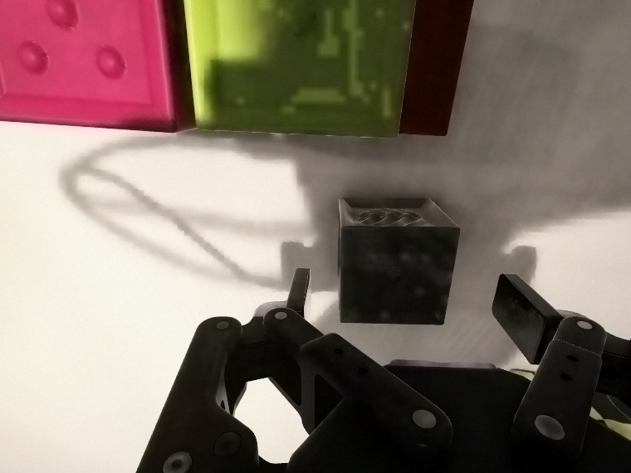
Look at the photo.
Which of these is closer to the viewer: the grey cube at pixel (381, 248) or the yellow green cube at pixel (330, 37)? Answer: the yellow green cube
Do you know how wide the grey cube at pixel (381, 248) is? (Unit: mm) Answer: roughly 55 mm
Estimate the distance that separates the grey cube at pixel (381, 248) and the yellow green cube at pixel (330, 37). (Unit: mm) Answer: roughly 99 mm
